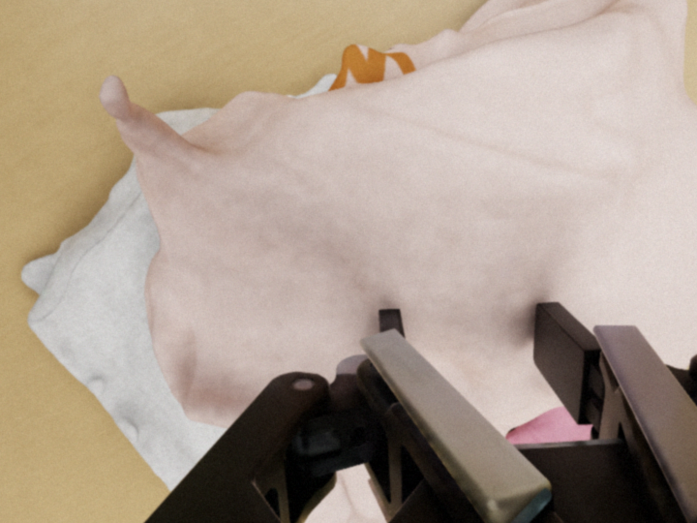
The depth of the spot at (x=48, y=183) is 0.277m.
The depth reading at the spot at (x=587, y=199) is 0.147m.
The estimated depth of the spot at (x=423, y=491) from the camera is 0.085m.
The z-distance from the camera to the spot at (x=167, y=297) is 0.183m.
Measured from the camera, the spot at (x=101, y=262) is 0.244m away.
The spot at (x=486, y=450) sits 0.077m from the camera.
